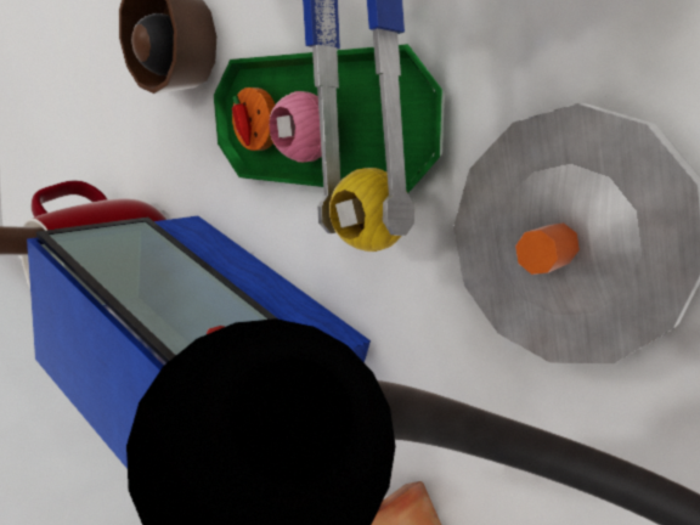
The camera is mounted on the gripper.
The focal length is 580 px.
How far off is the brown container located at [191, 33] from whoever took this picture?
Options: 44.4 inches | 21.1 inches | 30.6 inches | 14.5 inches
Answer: 14.5 inches
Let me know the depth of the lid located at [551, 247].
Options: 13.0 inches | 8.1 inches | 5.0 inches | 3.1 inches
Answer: 8.1 inches
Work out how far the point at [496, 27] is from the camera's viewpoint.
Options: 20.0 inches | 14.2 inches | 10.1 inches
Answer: 10.1 inches
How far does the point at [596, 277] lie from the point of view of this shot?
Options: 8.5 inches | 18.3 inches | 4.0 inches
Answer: 8.5 inches
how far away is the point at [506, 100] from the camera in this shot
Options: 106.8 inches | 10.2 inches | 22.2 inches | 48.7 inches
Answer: 10.2 inches
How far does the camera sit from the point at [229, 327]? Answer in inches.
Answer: 0.7 inches
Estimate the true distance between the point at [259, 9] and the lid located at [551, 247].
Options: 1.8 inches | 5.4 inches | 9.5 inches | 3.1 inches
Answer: 9.5 inches
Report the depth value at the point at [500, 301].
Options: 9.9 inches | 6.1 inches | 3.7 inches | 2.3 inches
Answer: 9.9 inches
